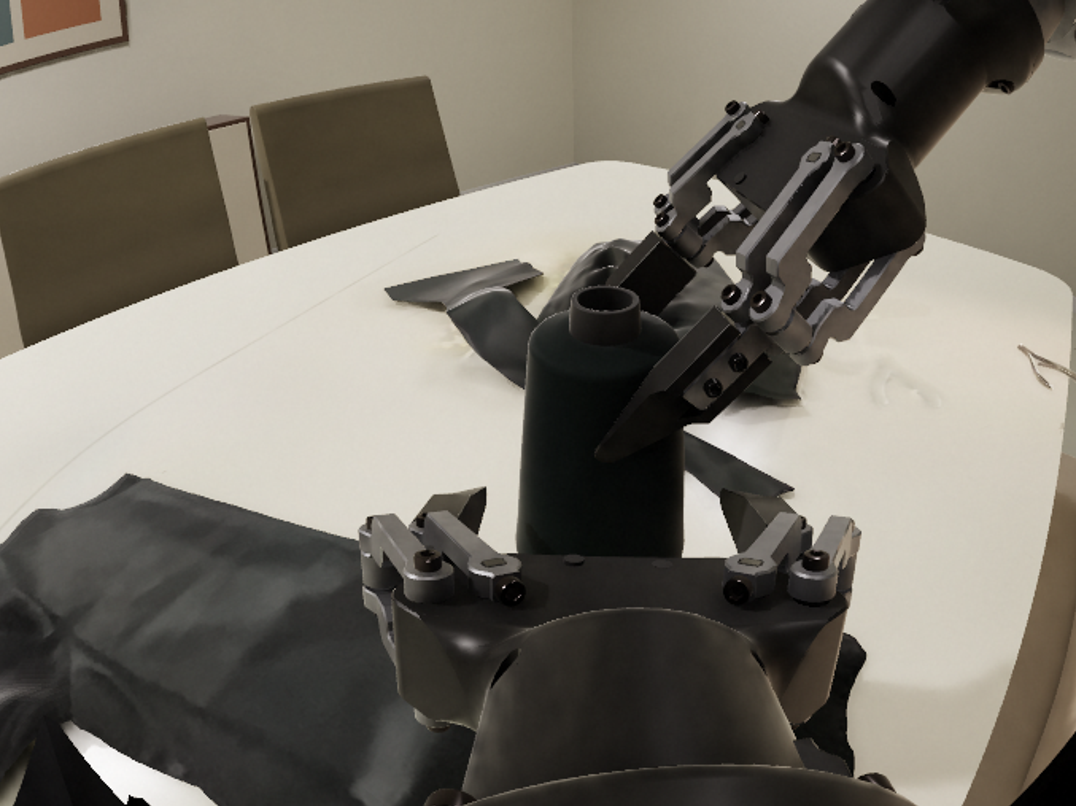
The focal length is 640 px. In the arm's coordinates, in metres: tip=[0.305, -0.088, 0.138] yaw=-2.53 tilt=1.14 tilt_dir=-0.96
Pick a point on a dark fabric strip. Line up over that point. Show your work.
Dark fabric strip: pixel (480, 302)
Going straight down, the gripper lands at: (600, 563)
Error right in the picture ≈ -0.110 m
Error up in the picture ≈ 0.391 m
Picture right, in the arm's axes = (cos(yaw), sin(yaw)) = (cos(-2.53), sin(-2.53)) = (-0.819, -0.574)
Picture up, in the arm's axes = (-sin(yaw), cos(yaw)) = (0.574, -0.819)
Move = error right × picture right + error up × picture up = -0.110 × (-0.819, -0.574) + 0.391 × (0.574, -0.819) = (0.315, -0.257) m
New position = tip + move = (0.305, -0.088) + (0.315, -0.257) = (0.620, -0.345) m
Length of the move = √(0.315² + (-0.257)²) = 0.407 m
Already lined up (within 0.02 m)? 0.407 ≥ 0.02, so no
